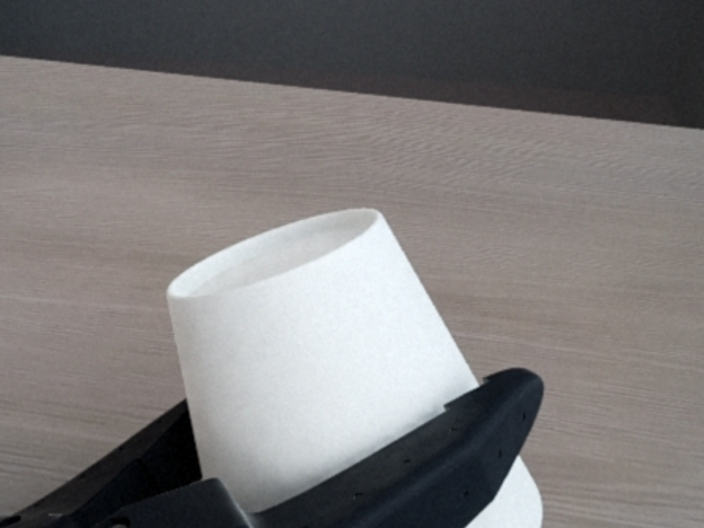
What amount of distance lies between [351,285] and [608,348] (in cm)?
18.8

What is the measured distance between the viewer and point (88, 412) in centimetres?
26.7

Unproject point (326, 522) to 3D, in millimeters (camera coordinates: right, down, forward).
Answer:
(-4, 40, 124)

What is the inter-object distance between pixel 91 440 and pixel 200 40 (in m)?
1.93

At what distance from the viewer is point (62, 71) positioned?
451mm

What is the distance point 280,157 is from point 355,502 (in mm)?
283

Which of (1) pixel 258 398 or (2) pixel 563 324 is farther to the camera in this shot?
(2) pixel 563 324

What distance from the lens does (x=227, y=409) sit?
5.77 inches

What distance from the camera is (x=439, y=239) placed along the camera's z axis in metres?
0.35

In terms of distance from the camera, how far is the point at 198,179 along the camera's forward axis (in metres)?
0.37

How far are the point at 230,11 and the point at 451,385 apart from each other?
1986 mm

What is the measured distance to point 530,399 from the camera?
14.6 cm

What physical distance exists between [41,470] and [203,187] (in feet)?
0.52

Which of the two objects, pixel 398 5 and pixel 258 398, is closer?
pixel 258 398

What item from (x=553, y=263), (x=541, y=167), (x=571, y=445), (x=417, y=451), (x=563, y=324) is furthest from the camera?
(x=541, y=167)

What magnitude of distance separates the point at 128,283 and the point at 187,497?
206mm

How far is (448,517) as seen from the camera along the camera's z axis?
0.432ft

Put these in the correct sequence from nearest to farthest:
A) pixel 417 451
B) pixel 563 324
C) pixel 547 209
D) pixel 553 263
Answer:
1. pixel 417 451
2. pixel 563 324
3. pixel 553 263
4. pixel 547 209

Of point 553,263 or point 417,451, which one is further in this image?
point 553,263

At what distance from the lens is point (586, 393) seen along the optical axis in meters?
0.28

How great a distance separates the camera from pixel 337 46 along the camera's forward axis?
6.681ft

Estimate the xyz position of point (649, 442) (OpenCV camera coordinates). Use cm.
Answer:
(10.0, 6.0, 26.8)

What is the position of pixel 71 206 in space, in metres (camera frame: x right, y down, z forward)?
(-0.124, -0.026, 0.354)
